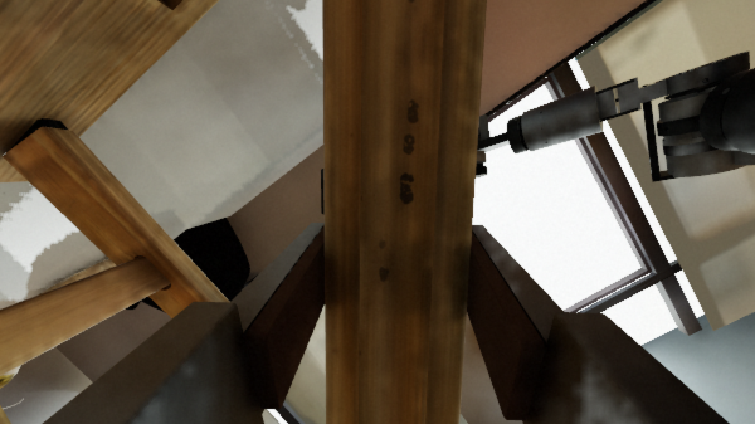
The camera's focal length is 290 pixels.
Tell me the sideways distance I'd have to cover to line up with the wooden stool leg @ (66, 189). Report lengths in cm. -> It's 20.8 cm left.
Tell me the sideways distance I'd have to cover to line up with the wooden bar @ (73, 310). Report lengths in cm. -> It's 16.8 cm left.
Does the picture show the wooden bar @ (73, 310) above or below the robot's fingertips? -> In the picture, the wooden bar @ (73, 310) is below the robot's fingertips.
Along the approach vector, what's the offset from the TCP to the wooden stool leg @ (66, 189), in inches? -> Approx. 3.7 in.
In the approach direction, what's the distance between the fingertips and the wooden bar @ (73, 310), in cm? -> The wooden bar @ (73, 310) is 4.1 cm ahead.
